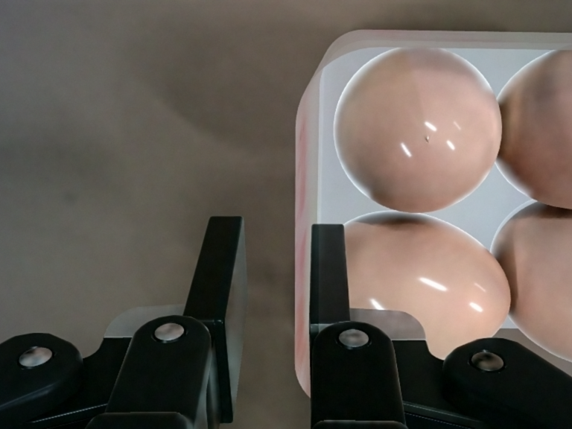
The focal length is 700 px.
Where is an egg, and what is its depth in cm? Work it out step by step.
Location: (396, 128)
Edges: (333, 130), (501, 130)
Apparent size = 501 - 333 = 168 px
True size: about 3.7 cm
Depth = focal length * true size / apparent size = 700 * 3.7 / 168 = 15.4 cm
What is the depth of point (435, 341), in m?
0.169
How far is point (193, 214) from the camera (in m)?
0.213
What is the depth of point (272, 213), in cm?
21.2
